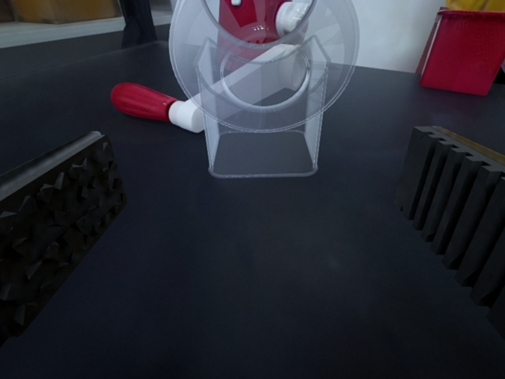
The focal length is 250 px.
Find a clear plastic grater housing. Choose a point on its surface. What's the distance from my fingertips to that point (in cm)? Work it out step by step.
Where the fingertips would meet: at (262, 169), depth ≈ 7.1 cm
Clear plastic grater housing: at (228, 40), depth ≈ 7.9 cm
Ahead = object depth − fingertip depth = 7.9 − 7.1 = 0.8 cm
Right of the fingertips ≈ -1.1 cm
Down from the fingertips ≈ -4.0 cm
Straight-line distance = √(ahead² + right² + down²) = √(0.8² + (-1.1)² + (-4.0)²) = 4.2 cm
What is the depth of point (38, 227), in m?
0.045
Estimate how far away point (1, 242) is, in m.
0.039
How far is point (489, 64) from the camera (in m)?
0.234
